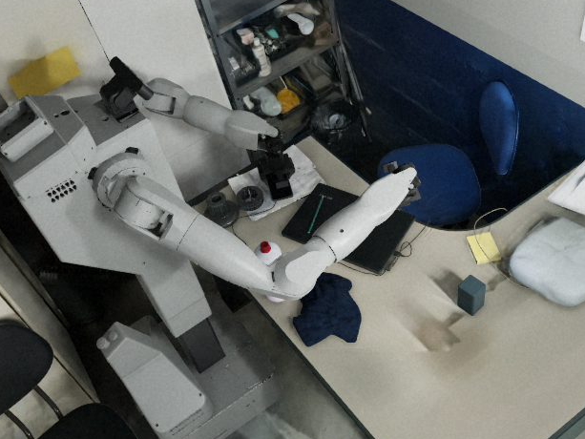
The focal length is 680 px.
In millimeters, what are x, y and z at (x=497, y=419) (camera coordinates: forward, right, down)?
(1822, 544, 531)

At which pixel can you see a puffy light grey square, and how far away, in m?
(571,266), 2.006 m

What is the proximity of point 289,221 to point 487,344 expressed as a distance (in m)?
0.771

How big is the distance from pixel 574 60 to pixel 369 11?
1087 millimetres

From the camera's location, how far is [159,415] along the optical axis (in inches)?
93.12

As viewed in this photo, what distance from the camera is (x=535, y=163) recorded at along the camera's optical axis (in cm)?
264.3

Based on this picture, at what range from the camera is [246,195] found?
97.43 inches

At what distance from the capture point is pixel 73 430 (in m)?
2.320

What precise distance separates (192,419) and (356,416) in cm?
76.3

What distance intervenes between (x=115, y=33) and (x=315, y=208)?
98.6cm

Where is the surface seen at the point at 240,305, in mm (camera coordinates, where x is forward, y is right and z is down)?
(3034, -235, 386)

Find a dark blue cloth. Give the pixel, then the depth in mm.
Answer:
[321,323], 2067 mm

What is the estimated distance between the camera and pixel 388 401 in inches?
74.82

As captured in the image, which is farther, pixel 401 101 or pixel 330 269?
pixel 401 101

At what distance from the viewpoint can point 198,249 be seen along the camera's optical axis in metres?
1.671

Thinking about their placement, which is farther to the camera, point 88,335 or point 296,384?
point 88,335

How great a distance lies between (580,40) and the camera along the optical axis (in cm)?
213.5

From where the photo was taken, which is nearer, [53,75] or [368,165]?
[53,75]

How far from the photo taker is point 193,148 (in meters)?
3.042

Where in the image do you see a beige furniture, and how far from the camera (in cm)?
[31,303], 253.7 cm
